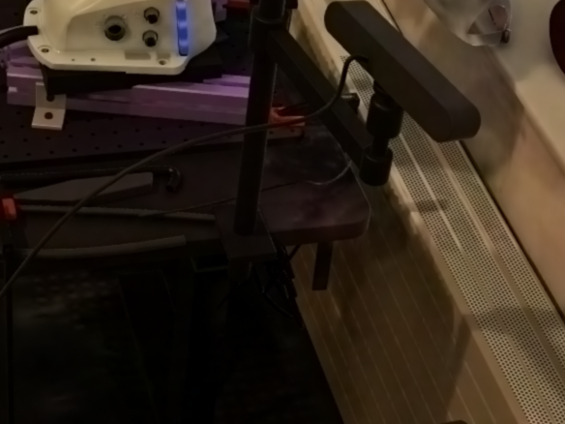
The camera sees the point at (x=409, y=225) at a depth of 6.0 feet.
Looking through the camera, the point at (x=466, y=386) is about 5.6 feet away.
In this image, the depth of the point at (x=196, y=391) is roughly 6.7 feet.
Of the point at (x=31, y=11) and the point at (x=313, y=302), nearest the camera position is the point at (x=31, y=11).
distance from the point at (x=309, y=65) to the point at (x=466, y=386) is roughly 1.8 feet
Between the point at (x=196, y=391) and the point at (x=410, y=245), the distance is 1.4 feet.
